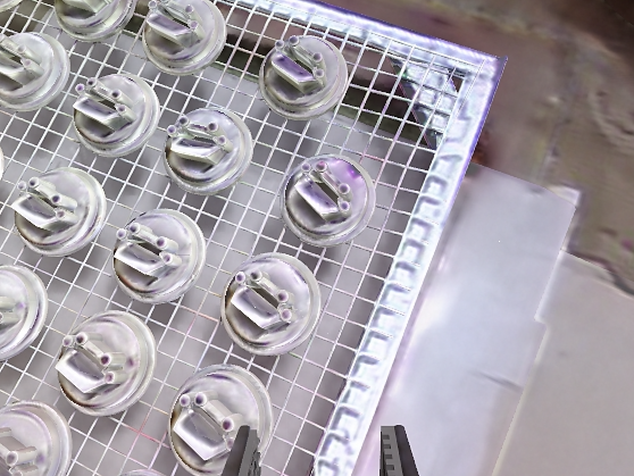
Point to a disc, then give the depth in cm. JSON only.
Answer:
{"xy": [124, 343], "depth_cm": 30.5}

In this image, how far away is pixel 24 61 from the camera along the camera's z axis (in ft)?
1.136

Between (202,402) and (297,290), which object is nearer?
(202,402)

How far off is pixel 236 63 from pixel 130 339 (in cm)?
26.1

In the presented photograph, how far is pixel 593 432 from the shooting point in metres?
0.325

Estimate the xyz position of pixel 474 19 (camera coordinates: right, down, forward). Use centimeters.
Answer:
(14.5, -20.1, 41.3)

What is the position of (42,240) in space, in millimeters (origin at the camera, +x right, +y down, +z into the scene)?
(-192, 1, 330)

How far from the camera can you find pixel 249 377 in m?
0.292

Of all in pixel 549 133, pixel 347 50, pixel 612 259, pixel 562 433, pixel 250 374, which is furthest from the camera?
pixel 347 50

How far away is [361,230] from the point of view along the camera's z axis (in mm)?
308

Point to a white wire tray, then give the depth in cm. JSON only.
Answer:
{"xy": [361, 389], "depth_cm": 28.5}

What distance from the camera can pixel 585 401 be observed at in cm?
33.0

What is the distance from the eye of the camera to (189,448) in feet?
0.920

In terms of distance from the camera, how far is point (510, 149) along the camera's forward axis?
0.381m

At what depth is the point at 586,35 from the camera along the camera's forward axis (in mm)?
399

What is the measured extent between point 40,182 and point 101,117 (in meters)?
0.061

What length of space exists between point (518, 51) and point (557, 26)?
0.044 meters

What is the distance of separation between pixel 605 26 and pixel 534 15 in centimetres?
6.2

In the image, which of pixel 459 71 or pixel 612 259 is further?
pixel 612 259
